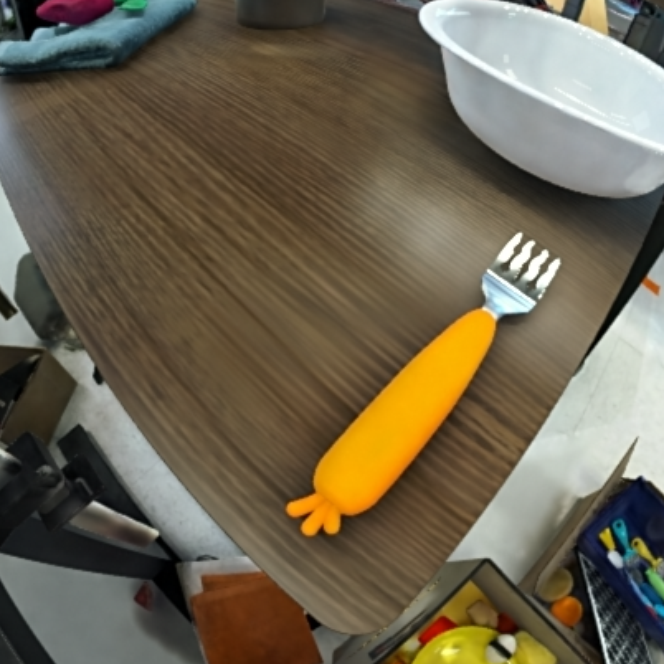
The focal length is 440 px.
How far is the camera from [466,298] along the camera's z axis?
17.8 cm

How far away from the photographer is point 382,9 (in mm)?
404

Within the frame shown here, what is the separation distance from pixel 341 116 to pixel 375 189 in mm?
76

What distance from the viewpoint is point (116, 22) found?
0.298 metres

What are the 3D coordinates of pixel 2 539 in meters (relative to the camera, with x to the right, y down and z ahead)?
(-0.143, 0.088, 0.138)

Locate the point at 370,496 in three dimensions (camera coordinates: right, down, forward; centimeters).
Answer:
(1.0, 4.6, 11.8)

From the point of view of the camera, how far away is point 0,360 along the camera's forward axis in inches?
30.94

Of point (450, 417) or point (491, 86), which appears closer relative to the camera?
point (450, 417)

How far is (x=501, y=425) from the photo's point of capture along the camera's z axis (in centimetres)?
14.7

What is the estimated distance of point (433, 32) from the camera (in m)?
0.180

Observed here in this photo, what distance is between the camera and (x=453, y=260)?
7.47 inches

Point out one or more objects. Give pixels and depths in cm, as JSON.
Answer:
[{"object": "orange handled fork", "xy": [418, 400], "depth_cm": 13.1}, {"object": "white bowl", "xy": [590, 121], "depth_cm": 14.3}, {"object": "light blue folded towel", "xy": [108, 32], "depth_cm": 28.0}]

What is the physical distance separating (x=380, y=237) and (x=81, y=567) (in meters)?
0.509

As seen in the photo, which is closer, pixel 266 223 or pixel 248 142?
pixel 266 223

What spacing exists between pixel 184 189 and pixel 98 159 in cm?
7.2

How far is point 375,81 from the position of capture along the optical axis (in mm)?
286

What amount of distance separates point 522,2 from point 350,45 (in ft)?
4.508

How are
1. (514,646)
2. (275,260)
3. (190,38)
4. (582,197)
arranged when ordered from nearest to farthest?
(275,260), (582,197), (190,38), (514,646)
